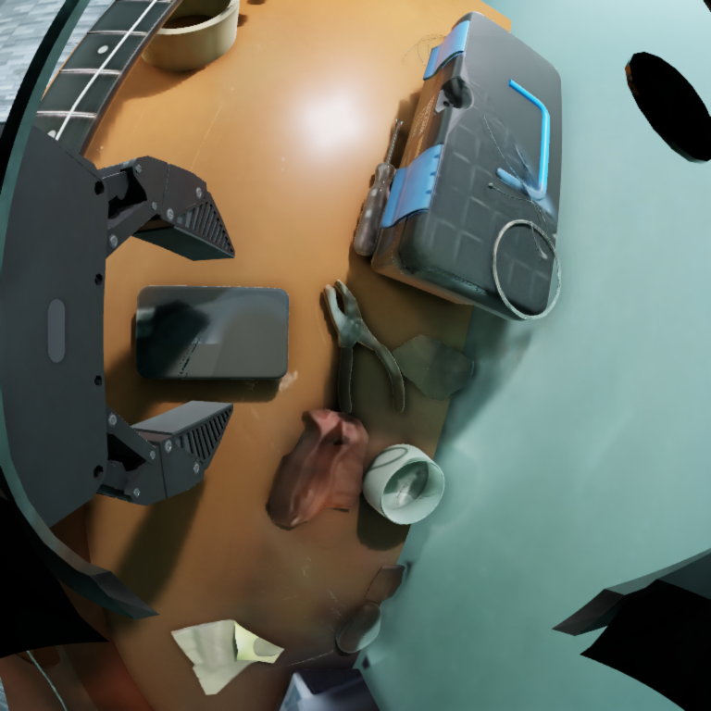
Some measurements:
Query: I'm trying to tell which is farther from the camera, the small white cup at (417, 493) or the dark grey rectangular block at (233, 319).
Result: the small white cup
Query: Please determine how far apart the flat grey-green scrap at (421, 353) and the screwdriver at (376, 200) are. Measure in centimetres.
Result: 12.6 centimetres
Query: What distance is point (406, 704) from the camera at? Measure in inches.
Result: 8.5 inches
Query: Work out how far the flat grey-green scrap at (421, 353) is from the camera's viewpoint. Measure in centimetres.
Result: 28.7 centimetres
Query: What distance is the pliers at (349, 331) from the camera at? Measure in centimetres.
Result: 25.9 centimetres
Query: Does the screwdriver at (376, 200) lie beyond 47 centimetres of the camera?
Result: no
